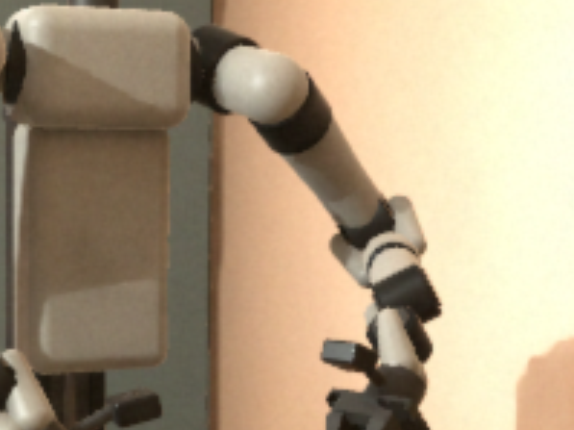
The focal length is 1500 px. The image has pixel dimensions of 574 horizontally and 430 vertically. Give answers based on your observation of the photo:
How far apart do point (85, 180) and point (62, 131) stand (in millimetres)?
61

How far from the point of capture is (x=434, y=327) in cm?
302.2

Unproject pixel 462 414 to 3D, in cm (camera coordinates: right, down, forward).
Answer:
(34.2, 38.7, 291.4)

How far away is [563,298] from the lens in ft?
8.484

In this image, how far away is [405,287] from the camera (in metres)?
1.599

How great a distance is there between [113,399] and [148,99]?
18.08 inches

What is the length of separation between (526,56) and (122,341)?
1227 mm

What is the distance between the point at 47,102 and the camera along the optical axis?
164.3 cm

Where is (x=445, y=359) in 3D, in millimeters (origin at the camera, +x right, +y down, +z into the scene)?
(315, 287, 2978)

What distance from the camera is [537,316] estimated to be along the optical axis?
2.663 m

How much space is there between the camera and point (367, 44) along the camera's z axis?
3.299 metres

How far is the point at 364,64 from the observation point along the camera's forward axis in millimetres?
3313

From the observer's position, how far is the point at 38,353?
66.46 inches

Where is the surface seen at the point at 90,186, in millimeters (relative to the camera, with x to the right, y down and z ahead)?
(-222, -32, 1701)

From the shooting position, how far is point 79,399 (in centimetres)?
184.5

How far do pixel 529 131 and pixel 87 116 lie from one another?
1210 millimetres
